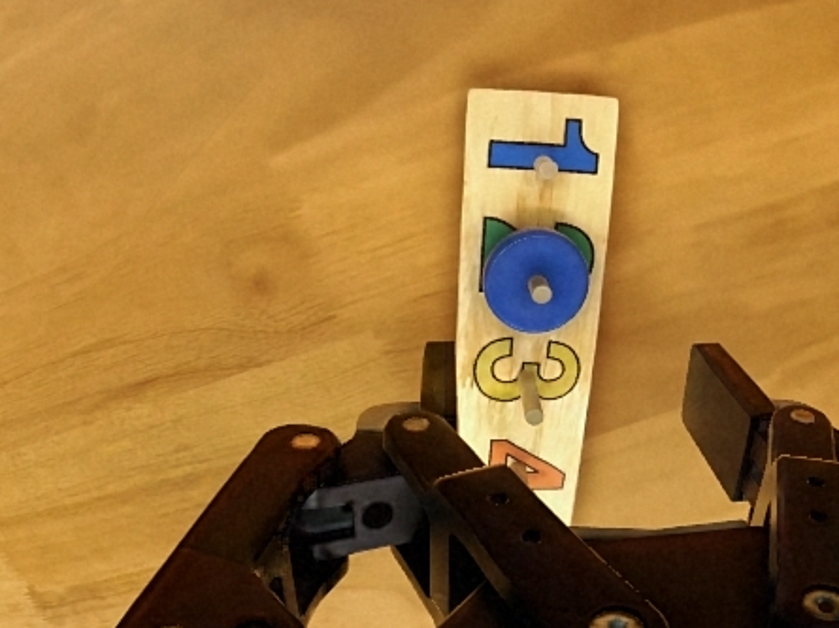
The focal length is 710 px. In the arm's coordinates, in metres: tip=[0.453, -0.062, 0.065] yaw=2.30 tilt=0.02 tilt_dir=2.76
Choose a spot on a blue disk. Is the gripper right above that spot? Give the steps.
Blue disk: pixel (572, 274)
Spot straight below the gripper: (527, 276)
Gap right in the image: about 0.016 m
Gap up in the image: about 0.001 m
Image right, in the arm's axes = (cos(yaw), sin(yaw)) = (cos(2.30), sin(2.30)) = (-0.666, 0.746)
Image up, in the arm's axes = (-sin(yaw), cos(yaw)) = (-0.746, -0.666)
Move = gap right * image right + gap up * image up = 0.016 * (-0.666, 0.746) + 0.001 * (-0.746, -0.666) = (-0.011, 0.011) m
Goal = tip + move = (0.453, -0.062) + (-0.011, 0.011) = (0.442, -0.051) m
Distance to move = sqrt((-0.011)^2 + 0.011^2) = 0.016 m
Lined up (within 0.02 m)? 0.016 < 0.02, so yes
